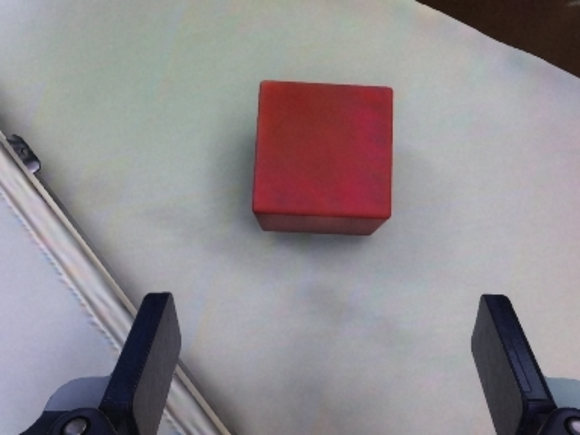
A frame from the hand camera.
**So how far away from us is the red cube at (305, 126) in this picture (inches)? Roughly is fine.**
Approximately 7in.

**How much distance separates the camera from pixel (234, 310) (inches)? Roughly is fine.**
It's about 9in away.

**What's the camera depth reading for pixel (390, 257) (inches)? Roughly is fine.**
9in or so.

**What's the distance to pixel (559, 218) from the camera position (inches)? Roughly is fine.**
The camera is 9in from pixel (559, 218).

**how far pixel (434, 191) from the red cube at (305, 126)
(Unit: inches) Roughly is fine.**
The distance is about 3in.

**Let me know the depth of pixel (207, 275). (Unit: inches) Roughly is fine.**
That's 9in.

